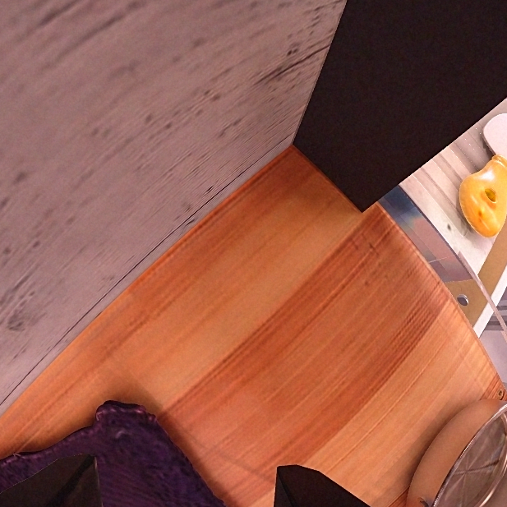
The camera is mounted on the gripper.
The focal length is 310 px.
**Question:** How much up or down, in tool terms, separates the jaws' aim from the yellow handled knife in mm?
**Answer:** up by 94

**Question:** Are the jaws nearer the point at 348,467 or the point at 383,283?
**Answer:** point at 348,467

**Question:** lateral offset of the yellow handled knife from the end effector's fingertips. (Unit: mm)
**Answer:** right by 125

**Question:** how far left or right do the fingers have to go to be in line with the point at 443,445
(Unit: mm)
**Answer:** right by 116

**Question:** Determine if the end effector, advanced 10 mm along its pointing direction, would still be short of the point at 443,445. Answer yes or no.
**Answer:** Yes

